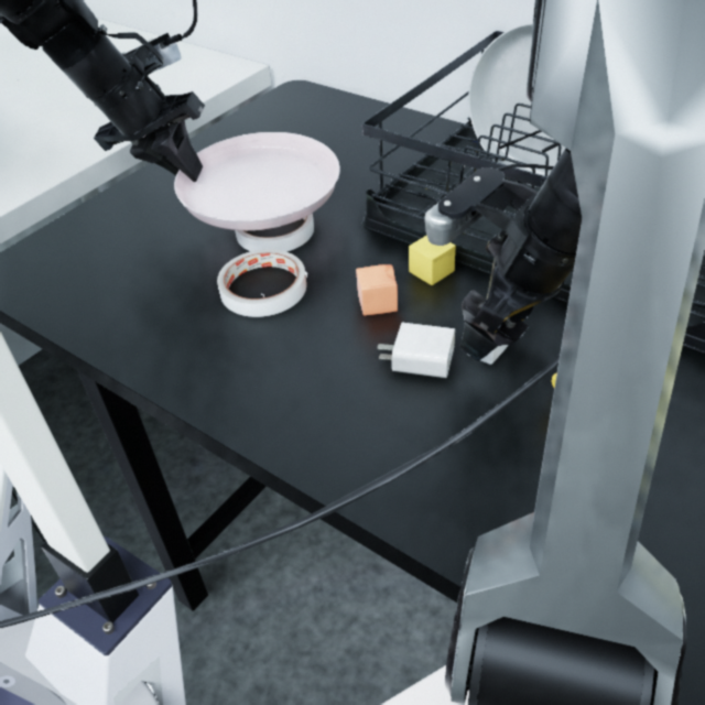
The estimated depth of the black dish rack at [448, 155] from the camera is 29.7 inches.
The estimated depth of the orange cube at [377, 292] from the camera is 29.9 inches.
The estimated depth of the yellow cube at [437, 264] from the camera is 31.2 inches.
